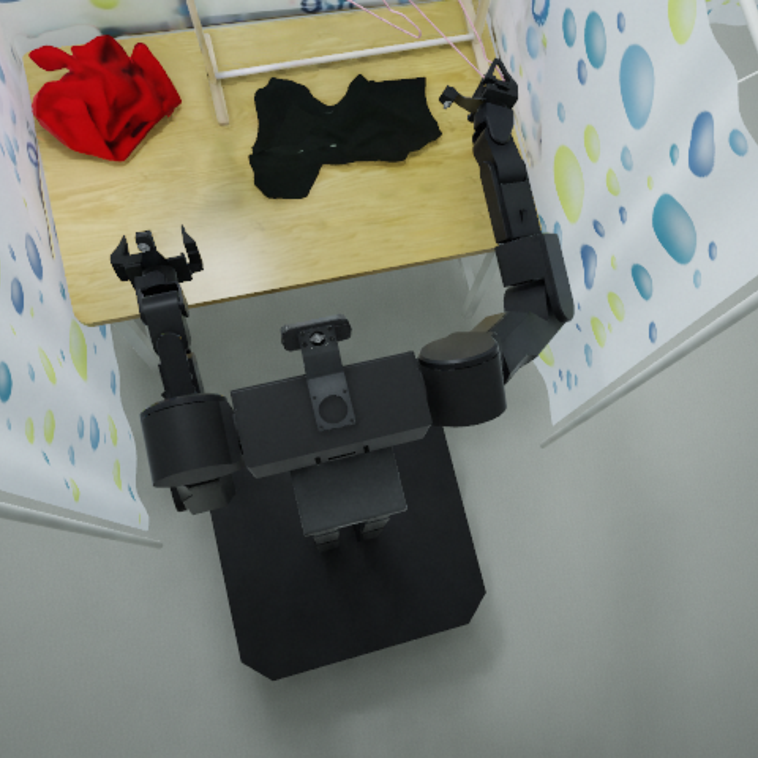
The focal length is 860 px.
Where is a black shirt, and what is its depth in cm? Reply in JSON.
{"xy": [288, 119], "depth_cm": 179.7}
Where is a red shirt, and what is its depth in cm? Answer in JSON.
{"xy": [87, 105], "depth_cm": 165.8}
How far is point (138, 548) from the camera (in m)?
2.268
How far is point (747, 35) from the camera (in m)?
2.968
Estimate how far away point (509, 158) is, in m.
1.572
